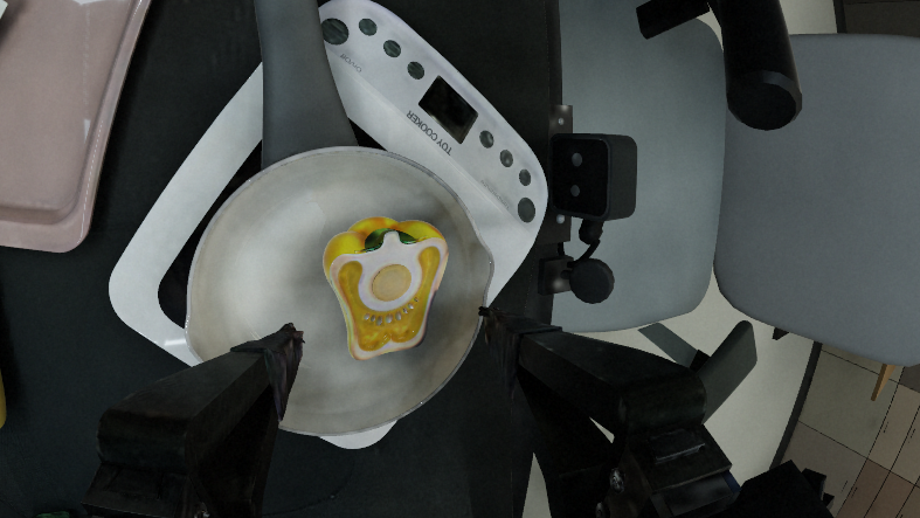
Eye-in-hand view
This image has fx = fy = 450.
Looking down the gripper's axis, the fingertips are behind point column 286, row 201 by five centimetres.
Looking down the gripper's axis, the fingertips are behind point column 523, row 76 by thirteen centimetres.
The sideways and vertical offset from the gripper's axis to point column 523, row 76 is eight centimetres right and seven centimetres up.
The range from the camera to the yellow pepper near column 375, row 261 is sixteen centimetres.
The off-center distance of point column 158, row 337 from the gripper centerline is ten centimetres left.
